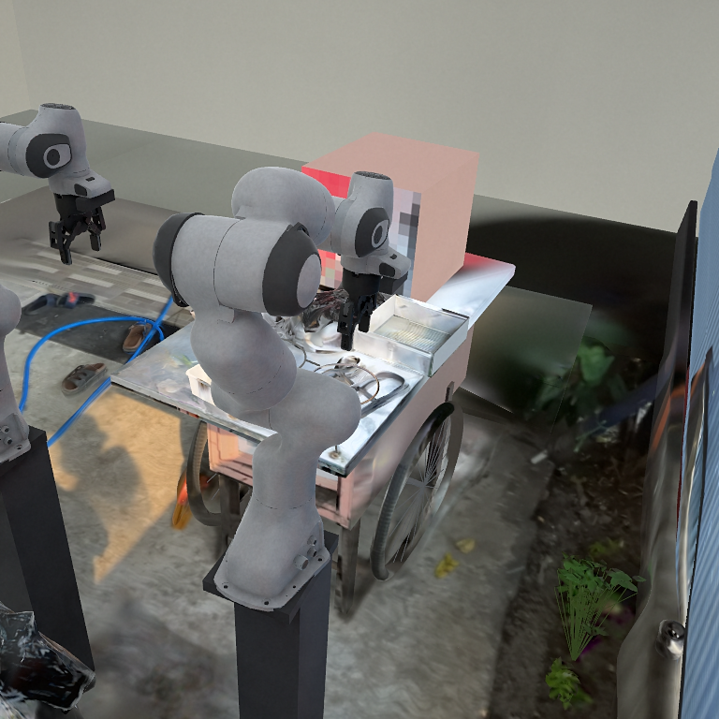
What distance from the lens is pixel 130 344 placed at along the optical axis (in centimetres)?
347.0

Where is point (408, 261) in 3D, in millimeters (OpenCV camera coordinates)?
(92, -184, 1386)

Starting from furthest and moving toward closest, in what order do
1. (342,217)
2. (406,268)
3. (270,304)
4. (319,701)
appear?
(319,701) > (406,268) > (342,217) > (270,304)

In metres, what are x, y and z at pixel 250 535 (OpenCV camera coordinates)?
(-0.188, 0.302, 1.270)

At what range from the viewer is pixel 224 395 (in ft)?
3.808

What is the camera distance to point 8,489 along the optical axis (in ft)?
5.149

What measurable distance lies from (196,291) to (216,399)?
0.314 metres

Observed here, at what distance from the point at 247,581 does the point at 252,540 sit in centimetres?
6.9

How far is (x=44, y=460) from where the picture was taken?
1652 mm

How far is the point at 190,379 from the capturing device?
1.764 metres

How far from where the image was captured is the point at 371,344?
1.965 m

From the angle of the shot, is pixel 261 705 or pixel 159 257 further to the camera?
pixel 261 705

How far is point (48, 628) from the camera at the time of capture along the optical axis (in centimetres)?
182.4

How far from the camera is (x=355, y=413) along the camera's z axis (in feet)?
3.771

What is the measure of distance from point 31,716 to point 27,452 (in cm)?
65.0

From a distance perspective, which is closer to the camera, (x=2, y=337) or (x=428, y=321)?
(x=2, y=337)

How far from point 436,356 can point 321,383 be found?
0.794 m
